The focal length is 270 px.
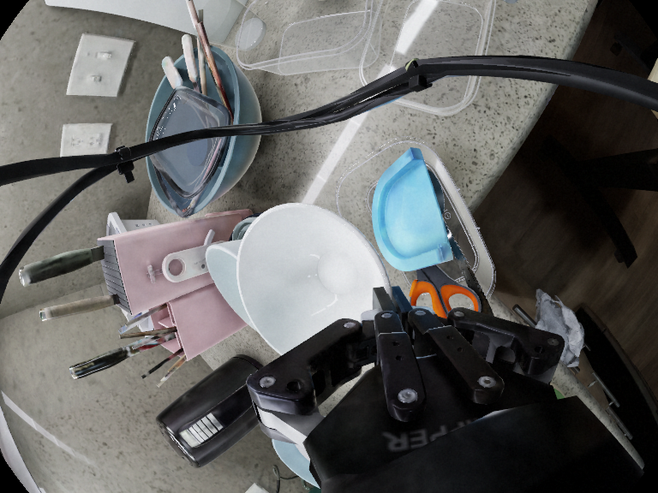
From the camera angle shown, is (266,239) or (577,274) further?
(577,274)

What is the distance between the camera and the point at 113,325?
1.770 feet

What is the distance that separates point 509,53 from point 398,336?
34.0cm

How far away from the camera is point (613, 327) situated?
726mm

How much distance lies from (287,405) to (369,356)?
0.053 m

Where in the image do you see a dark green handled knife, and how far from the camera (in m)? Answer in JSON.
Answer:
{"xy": [84, 256], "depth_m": 0.241}

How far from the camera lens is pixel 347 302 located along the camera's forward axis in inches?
8.93

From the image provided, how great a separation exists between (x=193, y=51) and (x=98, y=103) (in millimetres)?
259

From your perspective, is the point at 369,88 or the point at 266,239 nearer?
the point at 369,88

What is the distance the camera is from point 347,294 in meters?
0.229

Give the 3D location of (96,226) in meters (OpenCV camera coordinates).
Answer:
(-0.587, -0.051, 0.495)

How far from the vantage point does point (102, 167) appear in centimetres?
7.5

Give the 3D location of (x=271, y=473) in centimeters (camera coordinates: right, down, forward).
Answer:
(-13.9, 54.5, 46.8)

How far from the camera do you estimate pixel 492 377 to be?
0.213ft

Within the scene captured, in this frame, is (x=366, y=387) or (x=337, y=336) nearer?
(x=366, y=387)

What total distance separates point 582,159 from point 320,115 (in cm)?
125.7

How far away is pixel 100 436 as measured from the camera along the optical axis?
0.317 meters

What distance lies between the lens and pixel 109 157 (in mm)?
74
